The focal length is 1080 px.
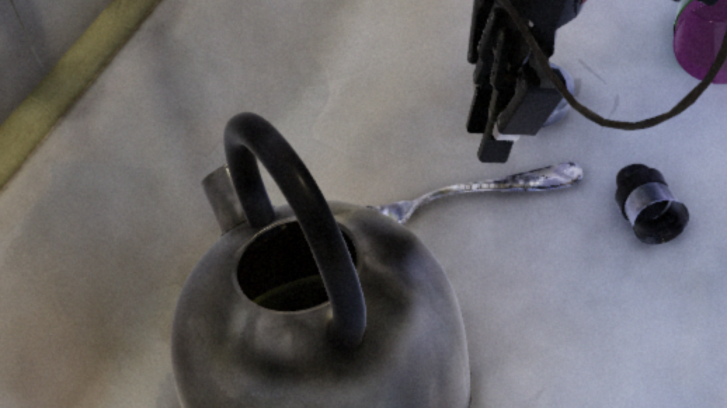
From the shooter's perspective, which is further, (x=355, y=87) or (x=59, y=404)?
(x=355, y=87)

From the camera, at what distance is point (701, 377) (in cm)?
69.0

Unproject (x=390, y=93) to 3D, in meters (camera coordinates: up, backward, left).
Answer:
(0.096, -0.938, -0.024)

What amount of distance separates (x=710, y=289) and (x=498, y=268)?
147 millimetres

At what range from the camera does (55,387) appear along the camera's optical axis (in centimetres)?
70.2

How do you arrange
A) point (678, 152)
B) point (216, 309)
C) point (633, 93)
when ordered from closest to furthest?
point (216, 309) → point (678, 152) → point (633, 93)

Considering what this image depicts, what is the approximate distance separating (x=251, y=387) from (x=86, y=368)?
6.76 inches

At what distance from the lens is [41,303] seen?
0.696 m

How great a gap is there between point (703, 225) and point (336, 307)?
0.343m

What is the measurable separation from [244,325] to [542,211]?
29.4 centimetres

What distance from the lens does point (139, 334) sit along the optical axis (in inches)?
30.17

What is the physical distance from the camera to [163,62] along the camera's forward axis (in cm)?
80.4

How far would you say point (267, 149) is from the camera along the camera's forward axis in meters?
0.556

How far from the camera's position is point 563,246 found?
78.8 centimetres

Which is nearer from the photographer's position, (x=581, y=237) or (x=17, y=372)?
(x=17, y=372)

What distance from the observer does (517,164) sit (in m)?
0.854

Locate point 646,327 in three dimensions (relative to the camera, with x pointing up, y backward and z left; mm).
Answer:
(-83, -726, -191)
